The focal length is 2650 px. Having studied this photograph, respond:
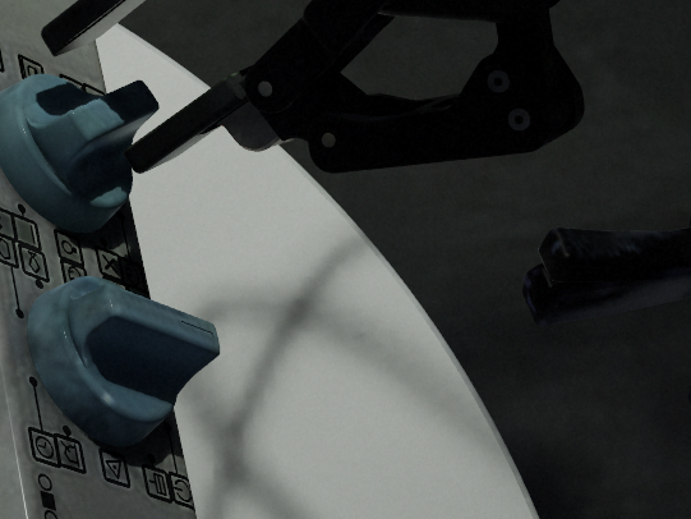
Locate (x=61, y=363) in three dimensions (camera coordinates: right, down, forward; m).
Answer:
(-0.065, 0.024, 0.603)

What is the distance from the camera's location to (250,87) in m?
0.611

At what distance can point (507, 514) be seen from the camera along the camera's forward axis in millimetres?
1001

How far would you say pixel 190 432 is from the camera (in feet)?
3.316

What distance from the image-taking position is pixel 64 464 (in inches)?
23.49

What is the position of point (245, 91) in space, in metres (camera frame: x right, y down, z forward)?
(-0.023, -0.039, 0.613)

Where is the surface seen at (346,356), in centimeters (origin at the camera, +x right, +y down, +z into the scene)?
(0.1, 3.8, 103.4)

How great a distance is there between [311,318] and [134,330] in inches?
17.29

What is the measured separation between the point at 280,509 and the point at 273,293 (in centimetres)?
9.6

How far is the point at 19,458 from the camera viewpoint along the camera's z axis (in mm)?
587

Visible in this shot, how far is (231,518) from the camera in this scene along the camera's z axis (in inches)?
39.07

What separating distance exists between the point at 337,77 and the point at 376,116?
2.2 cm

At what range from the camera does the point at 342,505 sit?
99.8 cm

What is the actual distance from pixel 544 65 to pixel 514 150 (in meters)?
0.020

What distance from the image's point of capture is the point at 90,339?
1.972 ft

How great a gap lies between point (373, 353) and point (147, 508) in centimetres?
42.6

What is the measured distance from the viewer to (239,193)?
1071 mm

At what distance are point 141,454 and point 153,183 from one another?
1.499 ft
